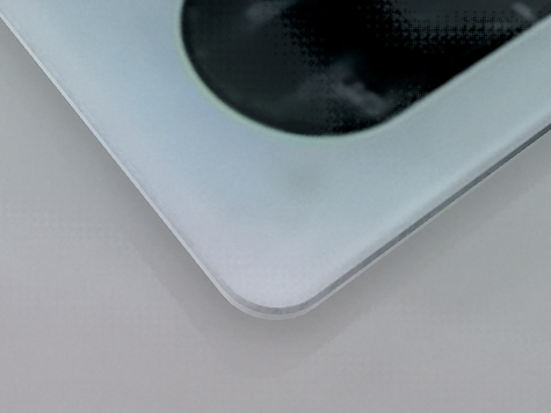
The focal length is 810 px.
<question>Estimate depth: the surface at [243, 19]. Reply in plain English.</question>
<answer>143 mm or so.</answer>
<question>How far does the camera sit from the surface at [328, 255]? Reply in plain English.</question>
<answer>Its depth is about 123 mm.</answer>
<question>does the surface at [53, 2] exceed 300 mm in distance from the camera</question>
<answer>no</answer>
